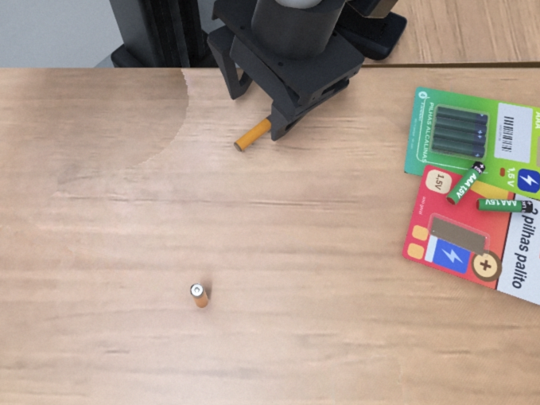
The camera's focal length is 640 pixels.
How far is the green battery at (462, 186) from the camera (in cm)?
56.5
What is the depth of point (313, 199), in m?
0.541
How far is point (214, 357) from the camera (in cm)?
48.8
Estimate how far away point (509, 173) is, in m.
0.547
